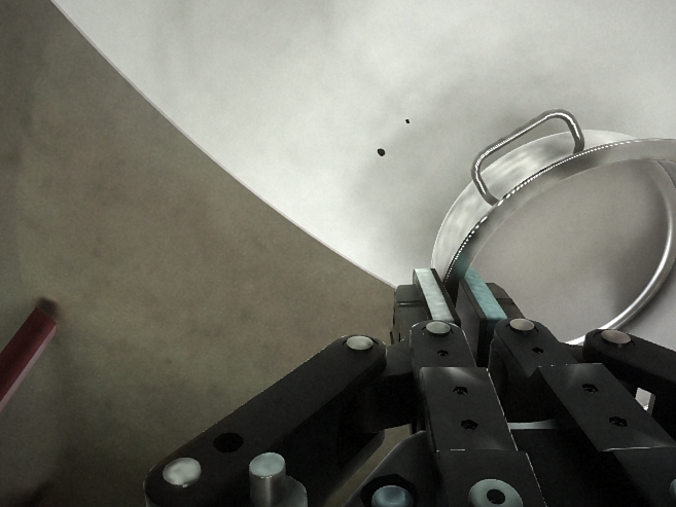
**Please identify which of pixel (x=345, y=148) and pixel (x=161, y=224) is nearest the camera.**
pixel (x=345, y=148)

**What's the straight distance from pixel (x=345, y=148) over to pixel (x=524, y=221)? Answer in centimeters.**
6.9 centimeters

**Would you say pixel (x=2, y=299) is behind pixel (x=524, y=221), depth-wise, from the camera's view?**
yes

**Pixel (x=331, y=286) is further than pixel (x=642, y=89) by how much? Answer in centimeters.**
85.0 centimeters

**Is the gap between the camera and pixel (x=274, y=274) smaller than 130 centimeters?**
yes

